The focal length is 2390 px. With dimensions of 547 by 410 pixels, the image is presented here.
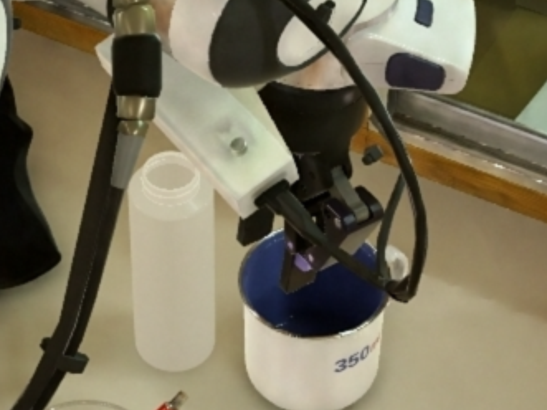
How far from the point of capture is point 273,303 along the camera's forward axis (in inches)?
62.19

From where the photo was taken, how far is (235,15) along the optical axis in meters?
1.114

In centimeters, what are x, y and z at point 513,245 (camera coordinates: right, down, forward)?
(16.5, 2.8, 164.9)

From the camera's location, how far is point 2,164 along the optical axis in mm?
1609

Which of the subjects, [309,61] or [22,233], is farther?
[22,233]

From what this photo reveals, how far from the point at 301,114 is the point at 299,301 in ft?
1.090

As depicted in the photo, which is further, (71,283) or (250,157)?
(250,157)

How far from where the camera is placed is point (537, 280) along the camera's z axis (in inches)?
64.08

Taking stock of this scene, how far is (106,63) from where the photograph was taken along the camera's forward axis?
127.3cm

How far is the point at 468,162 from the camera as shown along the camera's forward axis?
5.103ft

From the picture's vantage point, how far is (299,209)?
1207 millimetres

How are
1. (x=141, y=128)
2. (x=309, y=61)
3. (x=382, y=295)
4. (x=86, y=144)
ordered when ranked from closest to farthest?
(x=141, y=128) < (x=309, y=61) < (x=382, y=295) < (x=86, y=144)

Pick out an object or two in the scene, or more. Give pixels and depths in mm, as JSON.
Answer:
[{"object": "white bottle", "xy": [159, 309], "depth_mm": 1521}]

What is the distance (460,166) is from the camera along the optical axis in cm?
156.1

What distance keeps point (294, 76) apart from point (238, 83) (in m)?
0.105

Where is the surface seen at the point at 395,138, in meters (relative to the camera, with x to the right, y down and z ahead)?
(0.055, -0.030, 1.071)

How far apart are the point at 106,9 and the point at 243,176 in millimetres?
119

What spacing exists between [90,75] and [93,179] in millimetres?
993
